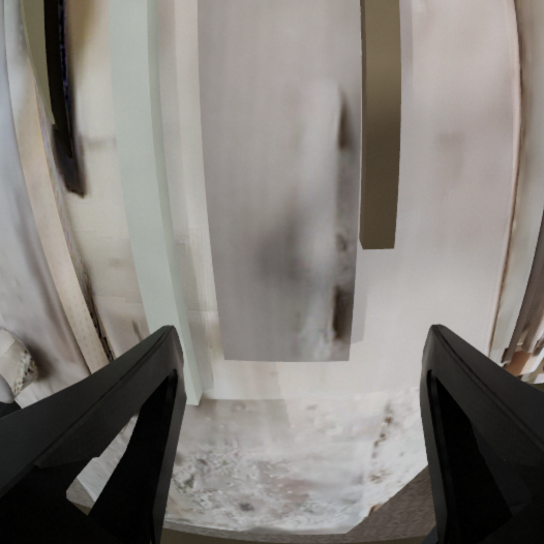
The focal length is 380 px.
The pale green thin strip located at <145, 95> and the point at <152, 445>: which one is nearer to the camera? I'd say the point at <152, 445>.
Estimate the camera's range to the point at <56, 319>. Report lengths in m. The point at <56, 319> sits about 0.15 m away.
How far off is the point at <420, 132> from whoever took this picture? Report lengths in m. Maybe 0.11 m.
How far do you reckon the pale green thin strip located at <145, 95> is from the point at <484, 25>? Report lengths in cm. Approximately 12 cm.
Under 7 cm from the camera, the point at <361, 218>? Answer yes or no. No.
